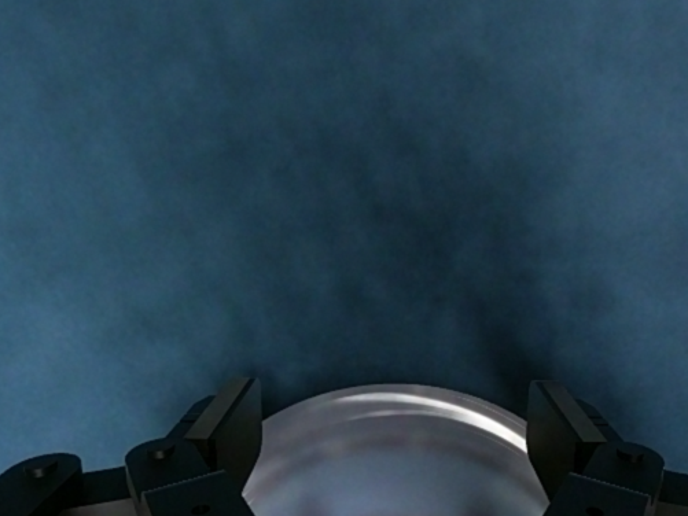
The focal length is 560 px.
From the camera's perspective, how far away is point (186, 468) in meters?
0.101

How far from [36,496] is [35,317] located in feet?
0.264

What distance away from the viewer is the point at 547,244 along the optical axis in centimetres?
14.8

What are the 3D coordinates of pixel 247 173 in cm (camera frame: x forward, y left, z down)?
(15.1, 2.5, -2.2)

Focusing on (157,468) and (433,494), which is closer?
(157,468)

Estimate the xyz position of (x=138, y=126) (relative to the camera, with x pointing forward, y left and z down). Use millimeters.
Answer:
(152, 52, -33)

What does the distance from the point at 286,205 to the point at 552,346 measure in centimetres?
8.4

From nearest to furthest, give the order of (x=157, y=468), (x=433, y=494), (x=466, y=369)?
1. (x=157, y=468)
2. (x=433, y=494)
3. (x=466, y=369)

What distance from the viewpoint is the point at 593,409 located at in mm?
131

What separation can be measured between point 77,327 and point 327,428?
0.074 meters

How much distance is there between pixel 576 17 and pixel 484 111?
0.105 feet

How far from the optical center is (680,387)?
0.497 ft

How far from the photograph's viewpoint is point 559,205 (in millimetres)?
146

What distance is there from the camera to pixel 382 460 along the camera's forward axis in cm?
14.6

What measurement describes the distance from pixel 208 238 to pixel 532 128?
91 millimetres

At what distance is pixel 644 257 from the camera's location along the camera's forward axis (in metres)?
0.146

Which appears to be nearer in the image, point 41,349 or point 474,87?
point 474,87

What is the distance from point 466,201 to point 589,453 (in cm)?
7.0

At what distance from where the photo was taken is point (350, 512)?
132mm

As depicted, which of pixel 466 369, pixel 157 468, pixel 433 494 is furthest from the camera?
pixel 466 369

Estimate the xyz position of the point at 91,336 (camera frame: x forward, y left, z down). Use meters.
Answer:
(0.163, 0.069, 0.022)

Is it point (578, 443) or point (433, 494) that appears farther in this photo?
point (433, 494)

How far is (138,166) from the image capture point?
15.3 cm
